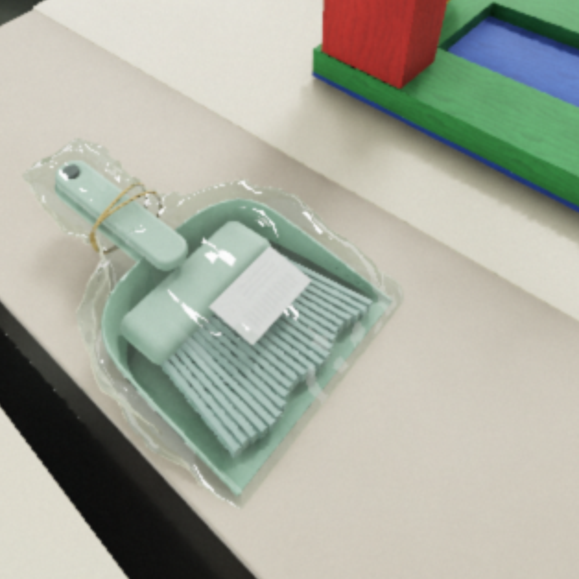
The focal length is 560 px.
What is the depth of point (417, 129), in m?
0.401
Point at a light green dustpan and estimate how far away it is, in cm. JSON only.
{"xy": [224, 377], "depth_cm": 26.9}
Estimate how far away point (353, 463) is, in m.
0.266
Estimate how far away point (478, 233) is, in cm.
34.3
